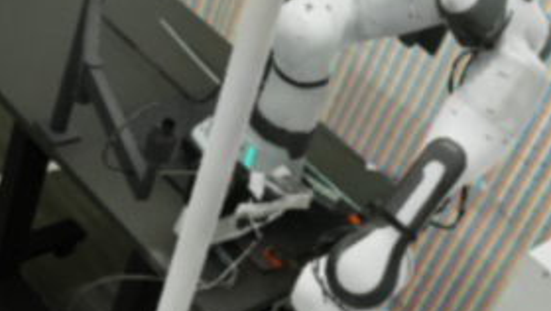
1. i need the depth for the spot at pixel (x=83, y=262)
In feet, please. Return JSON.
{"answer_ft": 9.6}
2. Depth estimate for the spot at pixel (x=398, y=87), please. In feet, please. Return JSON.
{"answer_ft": 8.8}
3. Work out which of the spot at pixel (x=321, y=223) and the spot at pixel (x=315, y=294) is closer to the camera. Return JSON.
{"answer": "spot at pixel (x=315, y=294)"}
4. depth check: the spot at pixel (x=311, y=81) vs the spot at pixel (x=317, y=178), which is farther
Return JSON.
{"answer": "spot at pixel (x=317, y=178)"}
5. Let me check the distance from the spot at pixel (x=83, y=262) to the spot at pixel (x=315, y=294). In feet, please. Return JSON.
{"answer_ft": 5.2}
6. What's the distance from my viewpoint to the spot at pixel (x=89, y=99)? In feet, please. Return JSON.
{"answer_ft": 4.9}
